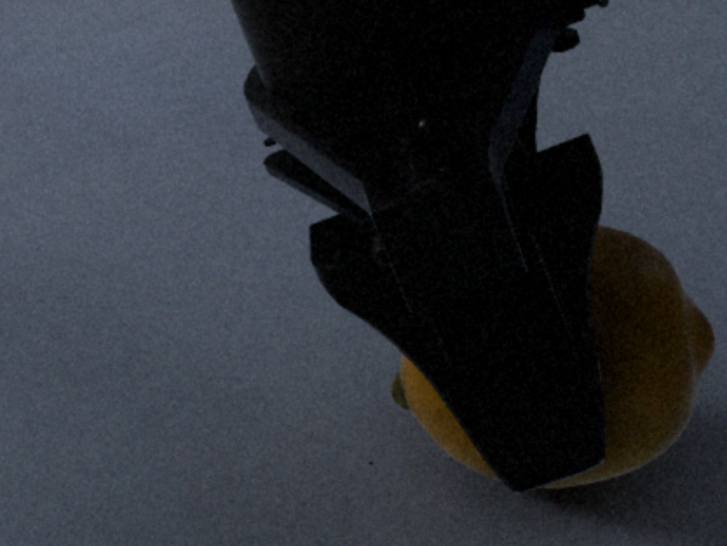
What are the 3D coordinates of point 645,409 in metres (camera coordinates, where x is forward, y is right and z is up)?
(0.342, 0.058, -0.028)

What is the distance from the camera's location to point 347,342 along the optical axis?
1.412 ft

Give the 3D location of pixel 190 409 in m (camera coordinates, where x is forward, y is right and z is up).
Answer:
(0.400, -0.041, -0.032)

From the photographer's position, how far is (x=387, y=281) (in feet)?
0.985

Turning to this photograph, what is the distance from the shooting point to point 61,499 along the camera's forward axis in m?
0.366

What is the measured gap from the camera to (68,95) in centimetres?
58.6

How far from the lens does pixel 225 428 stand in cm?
39.3

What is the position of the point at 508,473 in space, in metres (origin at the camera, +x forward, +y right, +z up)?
(0.340, 0.029, -0.041)

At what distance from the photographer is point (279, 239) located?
484mm

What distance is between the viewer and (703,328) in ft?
1.166

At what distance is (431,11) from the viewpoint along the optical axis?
0.302m

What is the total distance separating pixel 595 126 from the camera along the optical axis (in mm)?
568
